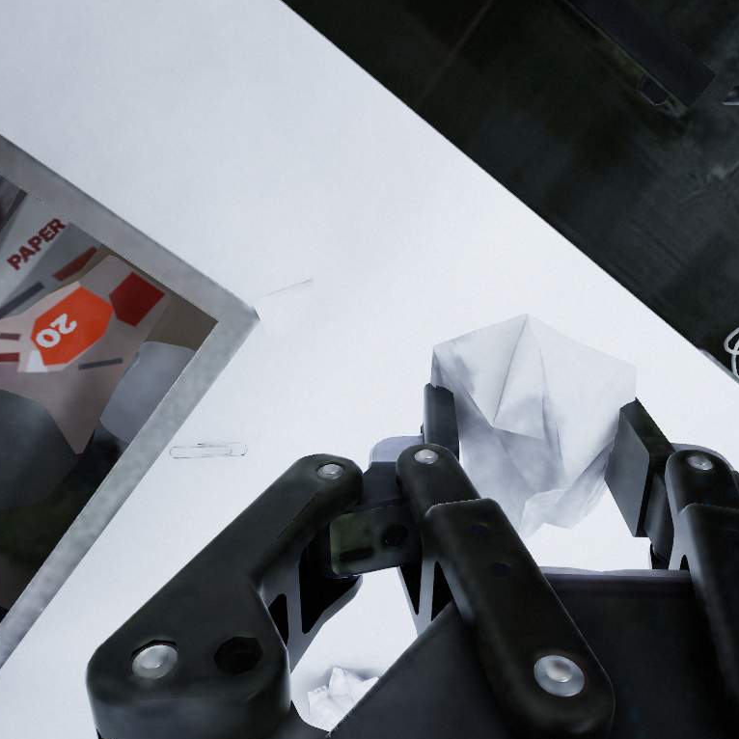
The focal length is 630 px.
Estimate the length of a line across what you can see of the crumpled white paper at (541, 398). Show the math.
Physical size ≈ 5.4 cm
Endpoints: (511, 318), (587, 515)
Apparent size = sqrt((587 - 511)^2 + (515 - 318)^2) = 211 px
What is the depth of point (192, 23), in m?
0.29
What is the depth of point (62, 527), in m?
0.68
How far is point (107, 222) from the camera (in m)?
0.33
